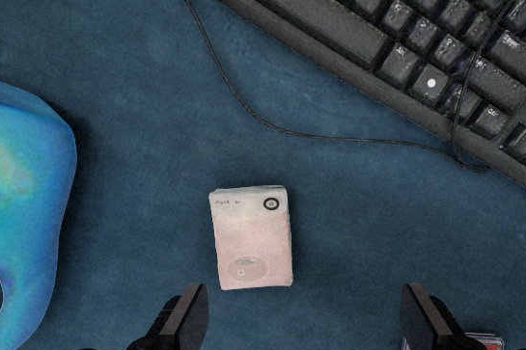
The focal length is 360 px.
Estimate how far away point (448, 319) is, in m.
0.14
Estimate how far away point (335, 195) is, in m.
0.27
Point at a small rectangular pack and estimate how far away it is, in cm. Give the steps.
Location: (248, 231)
Endpoints: (247, 187), (256, 287)
Size in the image = sqrt((256 - 247)^2 + (287 - 187)^2) = 100 px
Real size ≈ 7.4 cm
Distance = focal length * real size / size in the image = 360 * 7.4 / 100 = 26.6 cm
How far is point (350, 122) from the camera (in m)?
0.25
